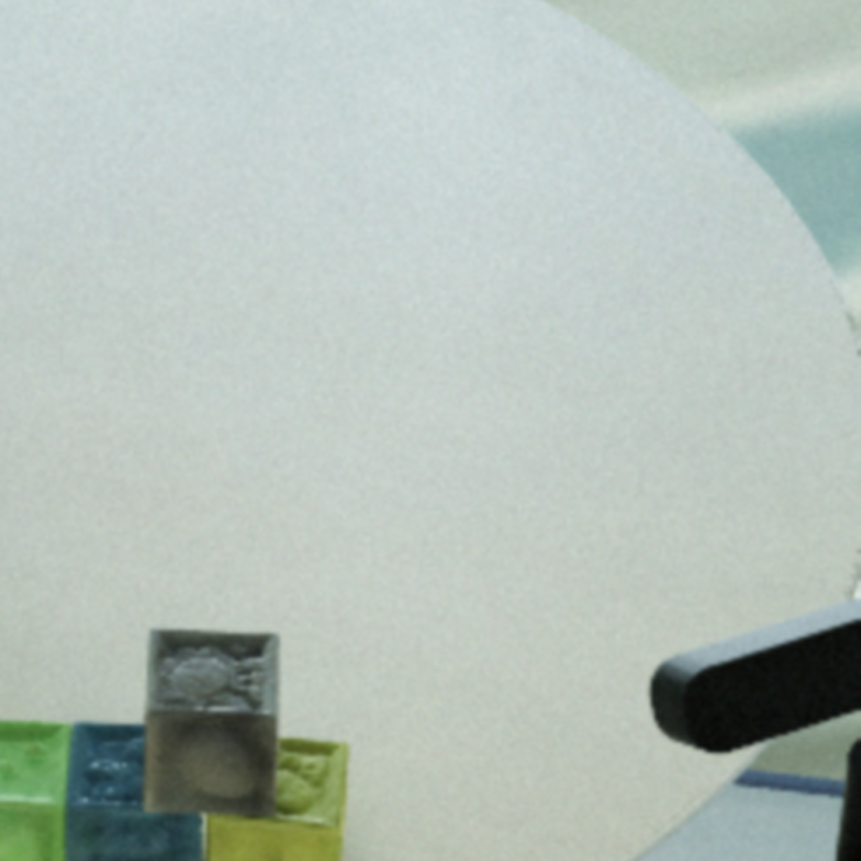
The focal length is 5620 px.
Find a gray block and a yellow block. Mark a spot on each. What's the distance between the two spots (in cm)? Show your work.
Gray block: at (232, 747), depth ≈ 227.9 cm
Yellow block: at (274, 848), depth ≈ 231.1 cm
Difference across the image ≈ 4.8 cm
Depth difference = 231.1 - 227.9 = 3.2 cm
Straight-line distance = sqrt(difference across the image^2 + depth difference^2) = sqrt(4.8^2 + 3.2^2) = 5.8 cm
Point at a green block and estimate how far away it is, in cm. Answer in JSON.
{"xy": [19, 785], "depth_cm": 232.5}
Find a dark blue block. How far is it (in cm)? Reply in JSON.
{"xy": [106, 813], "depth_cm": 231.5}
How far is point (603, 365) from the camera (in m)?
2.62
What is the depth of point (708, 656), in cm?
184.6
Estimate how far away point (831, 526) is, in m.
2.52
